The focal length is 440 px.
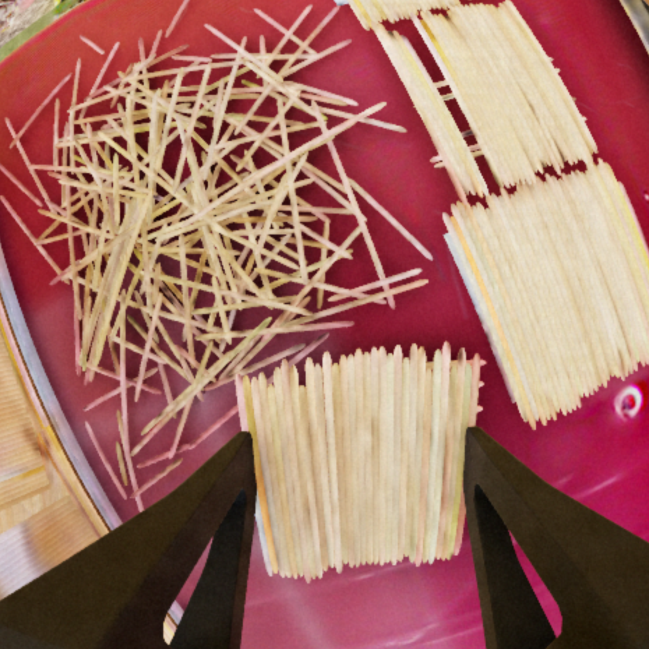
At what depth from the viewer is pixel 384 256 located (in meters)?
0.127

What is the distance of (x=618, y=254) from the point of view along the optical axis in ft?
0.383

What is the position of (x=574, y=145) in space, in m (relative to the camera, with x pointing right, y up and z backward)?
(0.078, 0.057, -0.115)

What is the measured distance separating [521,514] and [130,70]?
17.1 cm

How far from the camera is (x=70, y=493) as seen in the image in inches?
5.14

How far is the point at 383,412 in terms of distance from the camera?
4.17 inches

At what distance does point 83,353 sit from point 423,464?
112mm

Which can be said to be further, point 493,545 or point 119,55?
point 119,55

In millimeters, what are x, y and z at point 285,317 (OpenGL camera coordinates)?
(-11, 2, -124)

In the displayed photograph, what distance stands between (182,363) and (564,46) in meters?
0.170

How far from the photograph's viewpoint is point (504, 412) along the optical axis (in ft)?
0.410

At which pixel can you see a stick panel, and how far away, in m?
(360, 475), 0.107 m

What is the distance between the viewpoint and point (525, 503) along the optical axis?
0.214ft

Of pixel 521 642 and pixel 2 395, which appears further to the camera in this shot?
pixel 2 395

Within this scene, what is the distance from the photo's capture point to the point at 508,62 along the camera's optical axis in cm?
11.6

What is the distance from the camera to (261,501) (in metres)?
0.110

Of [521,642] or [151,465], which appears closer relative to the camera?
[521,642]

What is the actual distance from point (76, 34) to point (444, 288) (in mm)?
177
